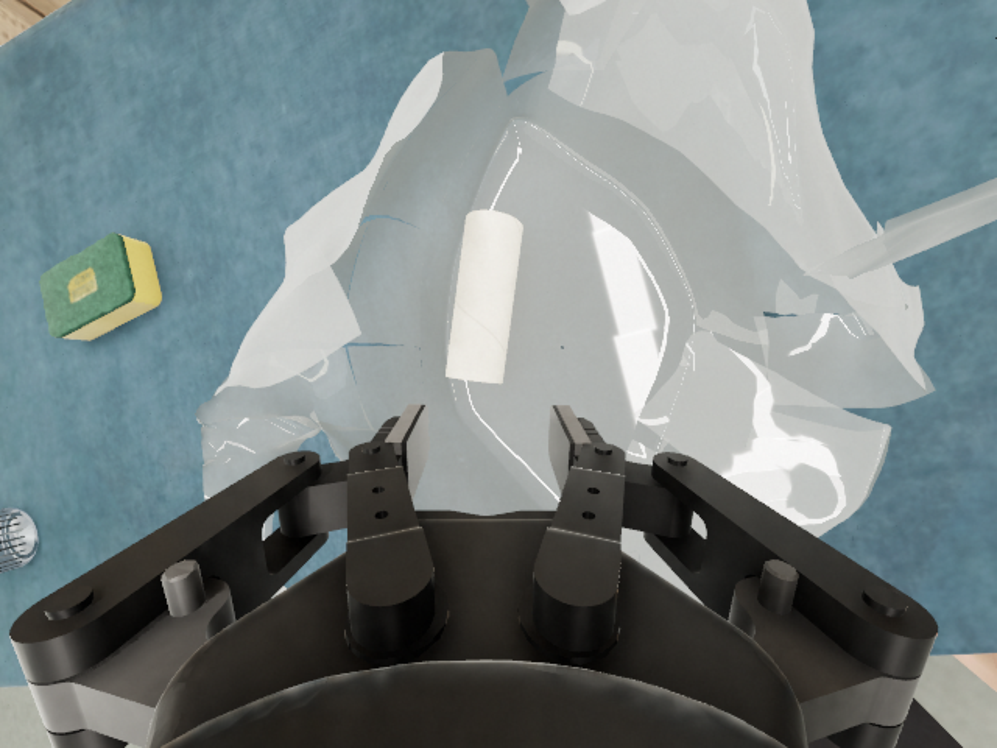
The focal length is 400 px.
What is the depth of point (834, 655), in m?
0.062
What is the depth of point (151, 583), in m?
0.065
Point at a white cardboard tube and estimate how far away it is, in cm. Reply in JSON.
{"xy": [497, 282], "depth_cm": 25.7}
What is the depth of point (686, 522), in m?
0.105
